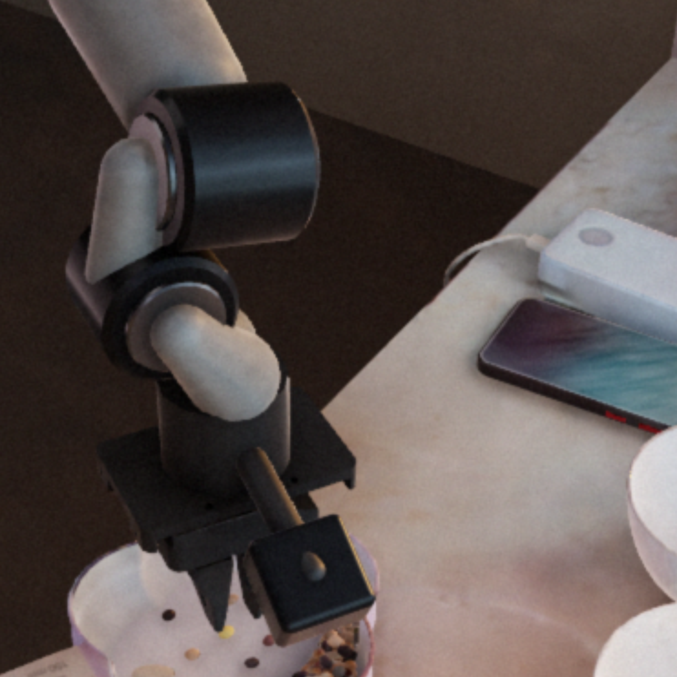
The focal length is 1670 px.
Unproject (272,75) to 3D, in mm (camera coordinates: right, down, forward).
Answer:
(-105, -421, 2678)

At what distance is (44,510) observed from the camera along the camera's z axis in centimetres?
193.8

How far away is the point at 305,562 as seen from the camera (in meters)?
0.68

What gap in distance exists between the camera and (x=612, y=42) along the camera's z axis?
230.8 cm

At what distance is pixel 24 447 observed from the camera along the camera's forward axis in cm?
202.0

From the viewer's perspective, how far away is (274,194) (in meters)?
0.64

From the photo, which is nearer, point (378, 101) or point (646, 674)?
point (646, 674)

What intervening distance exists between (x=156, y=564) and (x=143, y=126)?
10.82 inches

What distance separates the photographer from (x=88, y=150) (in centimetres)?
255.1

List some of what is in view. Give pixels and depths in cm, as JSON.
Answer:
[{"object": "smartphone", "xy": [652, 373], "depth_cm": 97.3}]

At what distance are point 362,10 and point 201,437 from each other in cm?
188.6

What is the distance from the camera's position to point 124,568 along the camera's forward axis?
81.8 centimetres

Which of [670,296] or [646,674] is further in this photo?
[670,296]

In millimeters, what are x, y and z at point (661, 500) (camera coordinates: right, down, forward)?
(170, 85, 876)

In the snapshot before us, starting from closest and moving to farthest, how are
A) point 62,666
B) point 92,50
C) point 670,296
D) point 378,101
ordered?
point 92,50 → point 62,666 → point 670,296 → point 378,101

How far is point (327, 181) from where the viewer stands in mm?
2505

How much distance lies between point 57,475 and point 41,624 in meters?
0.23

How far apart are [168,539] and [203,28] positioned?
217 millimetres
